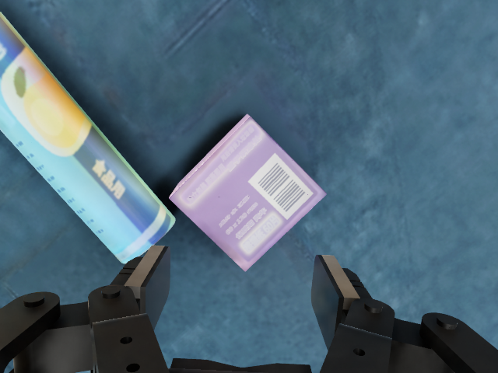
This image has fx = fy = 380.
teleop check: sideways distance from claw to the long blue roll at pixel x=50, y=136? 10.9cm left, roughly.
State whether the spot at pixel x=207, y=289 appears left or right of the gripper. The answer is left.
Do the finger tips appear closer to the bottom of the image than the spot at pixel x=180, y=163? Yes.
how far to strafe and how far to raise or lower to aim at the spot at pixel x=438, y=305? Slide 15.4cm right and 9.0cm down.
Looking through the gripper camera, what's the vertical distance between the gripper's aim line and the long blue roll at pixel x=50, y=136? Nudge it 4.9cm up.
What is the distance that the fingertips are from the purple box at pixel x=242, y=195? roughly 8.2cm
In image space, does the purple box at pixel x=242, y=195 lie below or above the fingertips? In the camera image, the purple box at pixel x=242, y=195 is above the fingertips.
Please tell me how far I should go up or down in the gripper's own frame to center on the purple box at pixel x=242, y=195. You'd move 1.3cm up.
